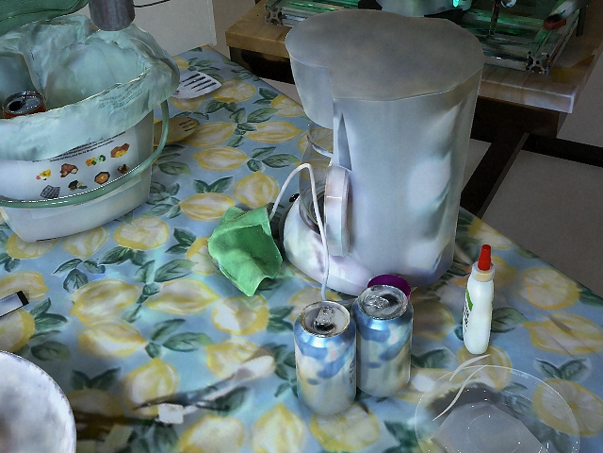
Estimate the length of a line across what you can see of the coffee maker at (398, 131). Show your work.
Real size ≈ 34.1 cm
Endpoints: (378, 10), (425, 285)
Apparent size = √((425 - 378)² + (285 - 10)²) = 279 px
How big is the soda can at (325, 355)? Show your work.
Real size ≈ 12.7 cm
Endpoints: (325, 301), (325, 414)
Apparent size = 414 - 301 = 113 px
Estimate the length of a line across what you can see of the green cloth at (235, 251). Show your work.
Real size ≈ 9.0 cm
Endpoints: (211, 255), (276, 246)
Apparent size = √((276 - 211)² + (255 - 246)²) = 66 px
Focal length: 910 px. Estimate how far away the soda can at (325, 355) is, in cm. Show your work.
Depth = focal length × real size / apparent size = 910 × 12.7 / 113 = 102.3 cm
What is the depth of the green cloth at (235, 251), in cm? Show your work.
Depth = focal length × real size / apparent size = 910 × 9.0 / 66 = 124.1 cm
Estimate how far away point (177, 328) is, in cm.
112.8
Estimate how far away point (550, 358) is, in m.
1.067
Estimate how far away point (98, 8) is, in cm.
114.8
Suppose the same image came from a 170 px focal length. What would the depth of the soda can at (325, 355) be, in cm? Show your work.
Depth = focal length × real size / apparent size = 170 × 12.7 / 113 = 19.1 cm
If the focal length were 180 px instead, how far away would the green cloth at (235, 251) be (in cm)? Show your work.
Depth = focal length × real size / apparent size = 180 × 9.0 / 66 = 24.5 cm
